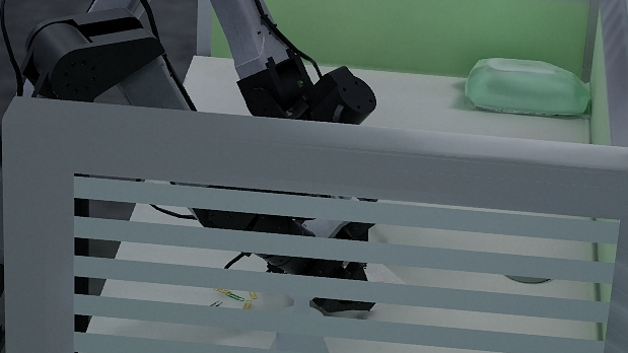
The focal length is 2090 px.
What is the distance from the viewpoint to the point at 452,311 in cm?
250.0

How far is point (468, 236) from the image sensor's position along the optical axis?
2677 millimetres

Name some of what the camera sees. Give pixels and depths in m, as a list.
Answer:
- green wet wipes pack [538, 84]: 3.020 m

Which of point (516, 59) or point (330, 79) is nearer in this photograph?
point (330, 79)

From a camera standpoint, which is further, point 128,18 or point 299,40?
point 299,40

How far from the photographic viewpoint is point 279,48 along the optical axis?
2604 millimetres

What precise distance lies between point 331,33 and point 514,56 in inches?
10.88

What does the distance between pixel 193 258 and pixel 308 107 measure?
235mm

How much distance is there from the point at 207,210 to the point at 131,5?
1.520 feet

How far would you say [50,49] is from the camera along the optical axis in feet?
7.181

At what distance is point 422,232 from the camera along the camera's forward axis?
268.1cm

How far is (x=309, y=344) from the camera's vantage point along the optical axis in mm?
2086

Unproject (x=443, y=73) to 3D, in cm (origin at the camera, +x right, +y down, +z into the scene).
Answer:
(19.5, -15.5, 314.5)

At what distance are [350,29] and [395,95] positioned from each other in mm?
133

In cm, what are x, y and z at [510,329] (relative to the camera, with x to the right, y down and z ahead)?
(23.2, 18.0, 247.0)

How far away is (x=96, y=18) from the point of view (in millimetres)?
2239

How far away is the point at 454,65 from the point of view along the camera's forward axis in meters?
3.137

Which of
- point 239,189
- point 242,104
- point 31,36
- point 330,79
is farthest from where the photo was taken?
point 242,104
